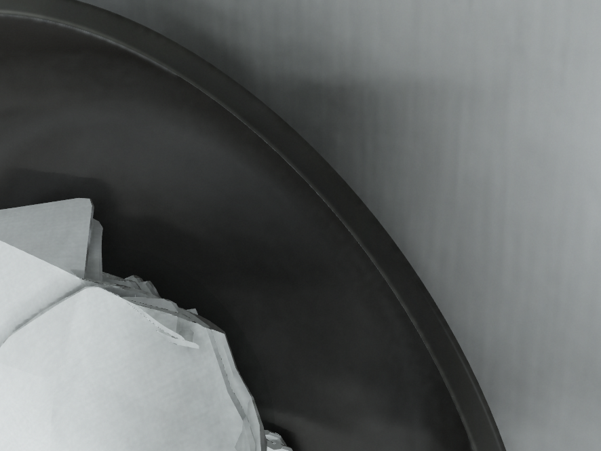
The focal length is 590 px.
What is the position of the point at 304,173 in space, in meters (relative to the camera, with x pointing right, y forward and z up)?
(0.001, 0.128, 0.012)

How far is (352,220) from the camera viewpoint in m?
0.13

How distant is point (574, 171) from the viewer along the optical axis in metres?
0.16

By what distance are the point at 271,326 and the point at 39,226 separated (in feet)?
0.29

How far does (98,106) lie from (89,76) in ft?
0.05

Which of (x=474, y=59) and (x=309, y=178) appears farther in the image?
(x=474, y=59)

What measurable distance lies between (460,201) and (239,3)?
0.10m

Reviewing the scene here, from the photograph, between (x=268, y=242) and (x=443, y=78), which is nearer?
(x=443, y=78)

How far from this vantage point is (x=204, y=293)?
222mm

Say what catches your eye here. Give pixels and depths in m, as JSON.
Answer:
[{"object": "white cloth", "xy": [30, 305], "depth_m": 0.193}]

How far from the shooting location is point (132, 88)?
0.20 meters

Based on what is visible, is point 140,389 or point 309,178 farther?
point 140,389

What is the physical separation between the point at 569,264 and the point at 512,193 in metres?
0.03

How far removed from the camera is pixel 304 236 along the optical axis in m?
0.20

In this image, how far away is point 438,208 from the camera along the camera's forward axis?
0.18 meters

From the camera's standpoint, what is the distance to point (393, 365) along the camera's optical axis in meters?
0.20

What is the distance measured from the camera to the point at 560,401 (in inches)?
7.10

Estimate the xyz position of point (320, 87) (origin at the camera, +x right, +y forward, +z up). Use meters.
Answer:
(0.006, 0.184, 0.044)
